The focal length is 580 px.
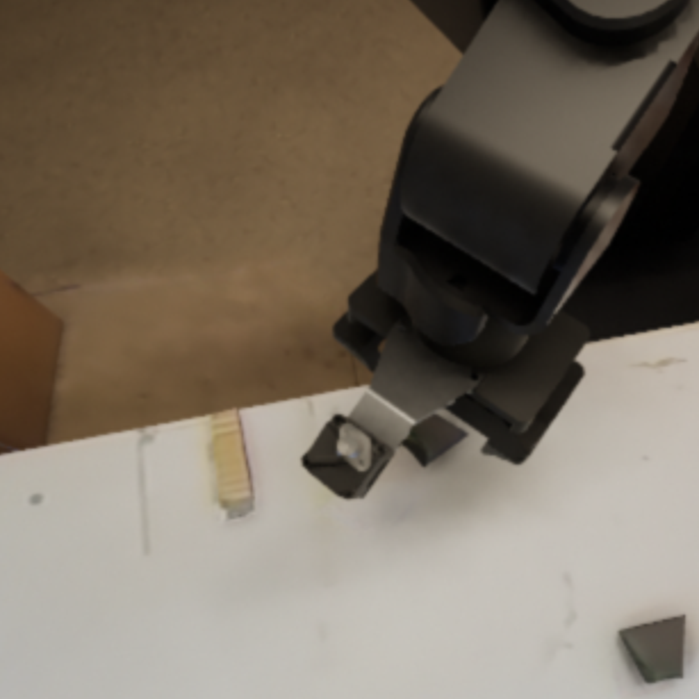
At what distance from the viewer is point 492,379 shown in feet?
0.828

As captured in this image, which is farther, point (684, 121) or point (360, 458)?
point (684, 121)

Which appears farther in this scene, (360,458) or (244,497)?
(244,497)

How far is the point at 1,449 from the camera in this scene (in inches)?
44.68

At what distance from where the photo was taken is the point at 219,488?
410 millimetres

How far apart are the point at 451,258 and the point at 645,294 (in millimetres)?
880

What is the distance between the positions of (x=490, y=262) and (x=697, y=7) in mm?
92

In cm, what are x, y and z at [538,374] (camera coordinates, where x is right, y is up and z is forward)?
(8.7, -1.2, 25.4)

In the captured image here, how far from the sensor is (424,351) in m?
0.256

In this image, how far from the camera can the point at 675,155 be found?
787mm

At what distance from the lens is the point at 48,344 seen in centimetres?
129.2

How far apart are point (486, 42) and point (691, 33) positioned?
59 mm

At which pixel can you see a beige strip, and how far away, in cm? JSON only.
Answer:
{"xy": [228, 447], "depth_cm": 42.1}

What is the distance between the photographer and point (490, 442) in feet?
0.877

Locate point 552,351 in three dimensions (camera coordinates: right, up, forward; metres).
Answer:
(0.096, -0.002, 0.260)

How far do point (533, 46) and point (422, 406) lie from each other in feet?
0.443

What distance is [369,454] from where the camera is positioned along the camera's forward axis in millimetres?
218
